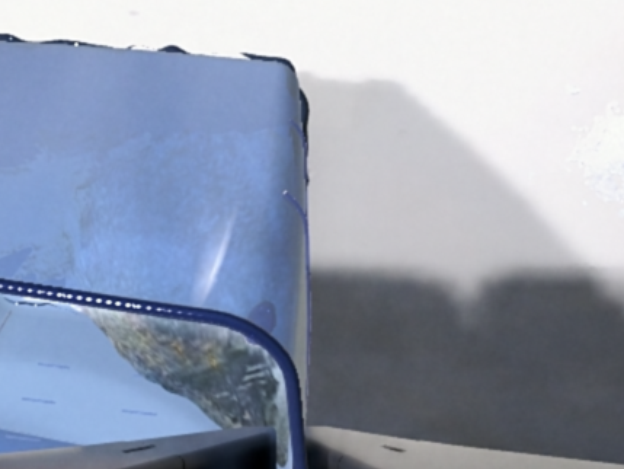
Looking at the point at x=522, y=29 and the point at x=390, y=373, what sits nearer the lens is the point at x=522, y=29.
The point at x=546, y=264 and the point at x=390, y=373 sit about 43 mm from each other.
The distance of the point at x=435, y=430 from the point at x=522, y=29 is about 94 mm.
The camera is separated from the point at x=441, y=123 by 192 mm.
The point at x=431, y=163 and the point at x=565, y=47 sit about 32 mm from each other.
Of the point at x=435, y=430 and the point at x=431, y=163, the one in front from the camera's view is the point at x=431, y=163.
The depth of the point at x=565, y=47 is 180 mm.
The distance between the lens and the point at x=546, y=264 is 205 mm.
